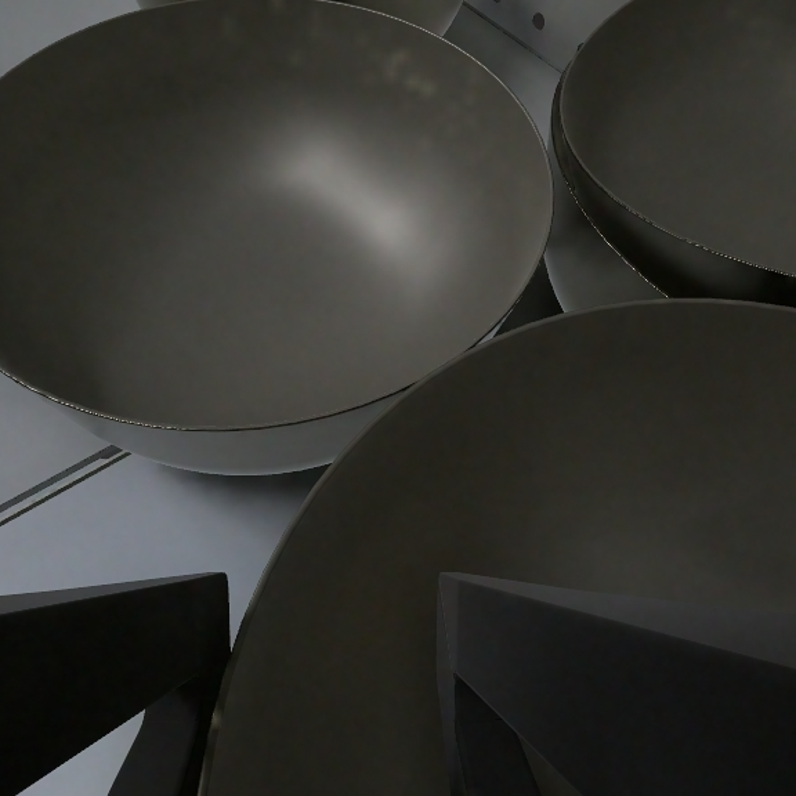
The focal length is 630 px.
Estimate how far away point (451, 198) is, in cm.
16.4
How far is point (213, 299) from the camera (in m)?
0.168
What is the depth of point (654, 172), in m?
0.166
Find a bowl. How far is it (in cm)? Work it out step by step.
Pixel: (64, 234)
Edge pixels: (19, 384), (454, 44)
Span in pixels = √((454 - 19)² + (384 - 44)²) = 552 px
Actual span ≈ 12.7 cm
Depth = focal length × actual span / span in pixels = 630 × 12.7 / 552 = 14.5 cm
